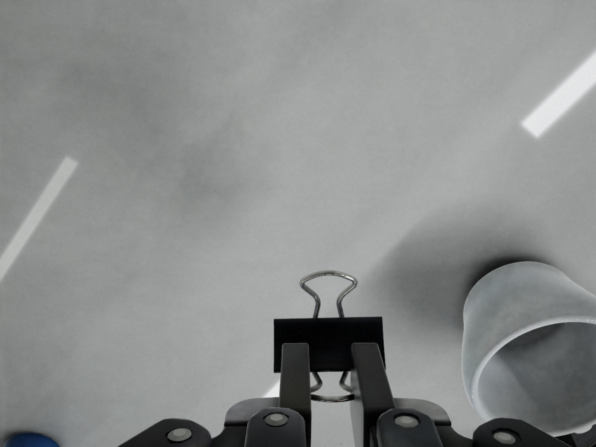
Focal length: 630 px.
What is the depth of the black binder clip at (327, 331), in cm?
18.3
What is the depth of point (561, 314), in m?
0.214
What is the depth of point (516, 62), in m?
0.217
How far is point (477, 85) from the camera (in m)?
0.221
